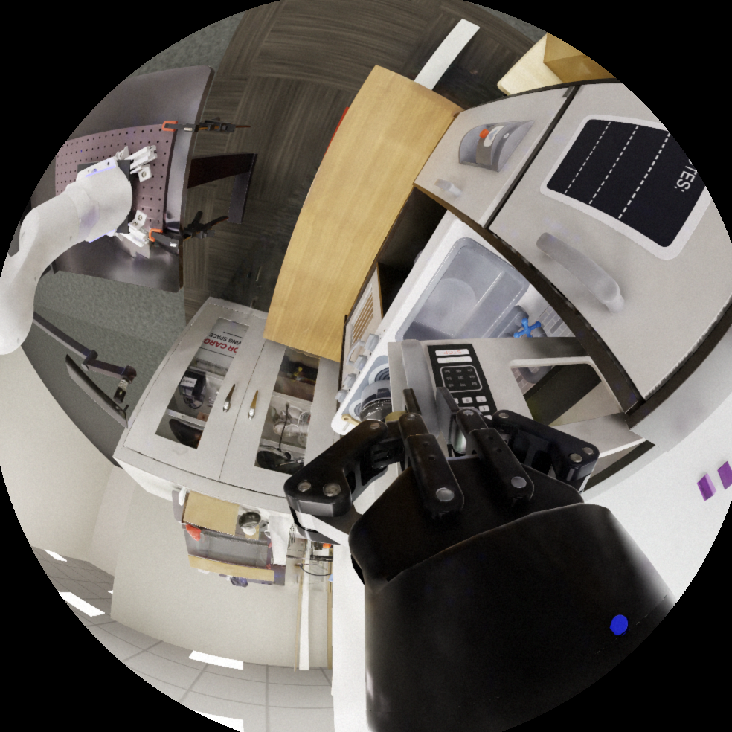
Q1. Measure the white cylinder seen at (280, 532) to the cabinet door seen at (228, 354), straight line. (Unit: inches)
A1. About 33.4 in apart.

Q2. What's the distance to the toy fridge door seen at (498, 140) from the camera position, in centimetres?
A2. Roughly 24.2 cm.

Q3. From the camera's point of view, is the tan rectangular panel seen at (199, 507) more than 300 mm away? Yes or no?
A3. Yes

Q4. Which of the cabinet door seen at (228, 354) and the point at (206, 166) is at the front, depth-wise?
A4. The point at (206, 166), I think.

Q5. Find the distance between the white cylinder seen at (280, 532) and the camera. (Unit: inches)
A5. I'd say 31.8 in.

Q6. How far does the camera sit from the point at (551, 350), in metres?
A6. Close to 0.236 m.

